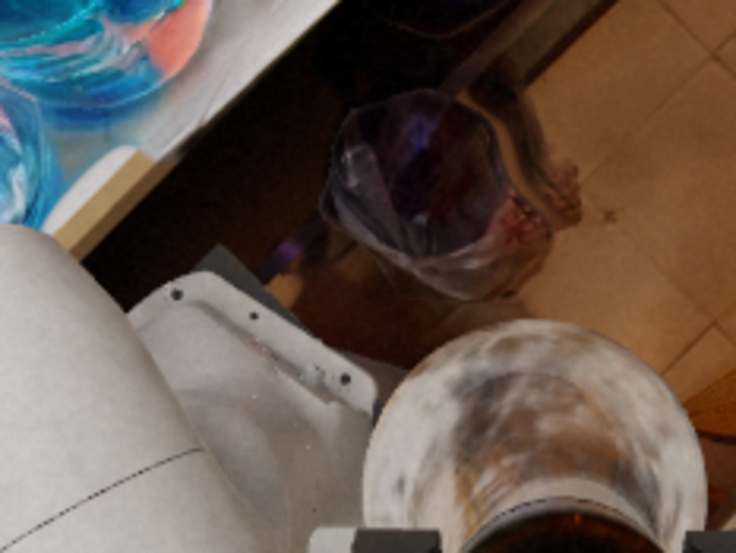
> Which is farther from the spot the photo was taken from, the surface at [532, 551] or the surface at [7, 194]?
surface at [7, 194]
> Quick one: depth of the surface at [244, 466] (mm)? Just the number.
520
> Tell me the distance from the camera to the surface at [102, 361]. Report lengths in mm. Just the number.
420
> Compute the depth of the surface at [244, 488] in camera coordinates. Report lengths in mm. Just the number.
496
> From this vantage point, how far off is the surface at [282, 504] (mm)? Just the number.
499
